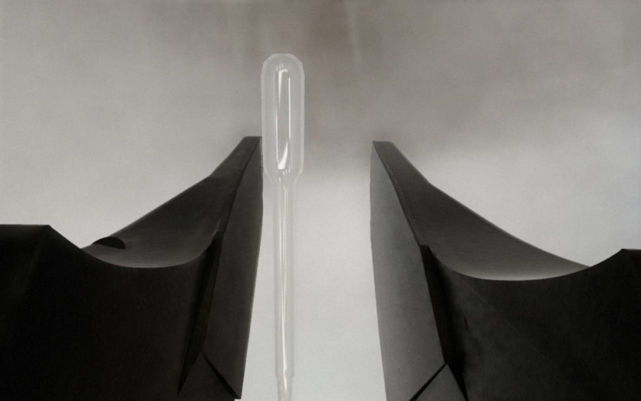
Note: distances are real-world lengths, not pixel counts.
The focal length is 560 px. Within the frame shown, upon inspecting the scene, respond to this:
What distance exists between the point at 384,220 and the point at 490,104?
0.236ft

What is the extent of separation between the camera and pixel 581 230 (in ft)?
0.618

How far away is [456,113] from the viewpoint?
17.2 centimetres

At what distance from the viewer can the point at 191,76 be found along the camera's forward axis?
16.6 cm

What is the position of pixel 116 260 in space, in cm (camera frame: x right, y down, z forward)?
(-2.5, 0.7, 6.8)

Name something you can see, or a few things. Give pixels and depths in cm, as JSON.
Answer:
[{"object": "clear pipette", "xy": [288, 68], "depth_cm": 15.3}]

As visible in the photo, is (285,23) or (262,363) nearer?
(285,23)

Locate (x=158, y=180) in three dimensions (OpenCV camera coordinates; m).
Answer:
(-0.052, -0.006, 0.178)

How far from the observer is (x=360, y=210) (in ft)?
0.603

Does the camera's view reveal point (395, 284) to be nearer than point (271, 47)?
Yes

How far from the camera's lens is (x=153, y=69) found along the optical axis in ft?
0.541

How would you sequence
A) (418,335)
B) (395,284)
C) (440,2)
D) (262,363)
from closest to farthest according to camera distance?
(418,335)
(395,284)
(440,2)
(262,363)

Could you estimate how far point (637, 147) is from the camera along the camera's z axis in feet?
0.583

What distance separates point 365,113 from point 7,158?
0.369 ft

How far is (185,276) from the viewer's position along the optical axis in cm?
6.9

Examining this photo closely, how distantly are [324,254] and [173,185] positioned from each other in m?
0.055

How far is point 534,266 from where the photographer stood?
6.9cm

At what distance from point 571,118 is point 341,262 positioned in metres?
0.087
